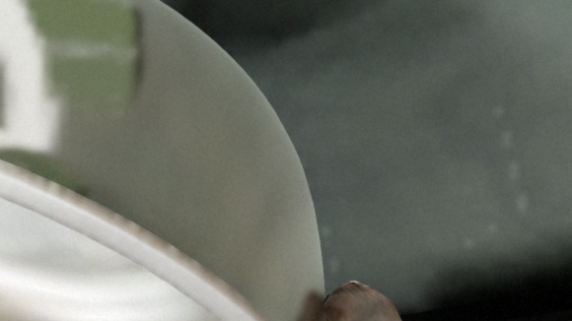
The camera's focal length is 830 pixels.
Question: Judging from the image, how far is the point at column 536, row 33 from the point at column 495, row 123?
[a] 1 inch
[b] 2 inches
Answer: a

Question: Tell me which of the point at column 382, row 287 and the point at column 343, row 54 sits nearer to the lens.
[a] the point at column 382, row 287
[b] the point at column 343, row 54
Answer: b

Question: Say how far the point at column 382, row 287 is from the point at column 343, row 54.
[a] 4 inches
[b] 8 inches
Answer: a

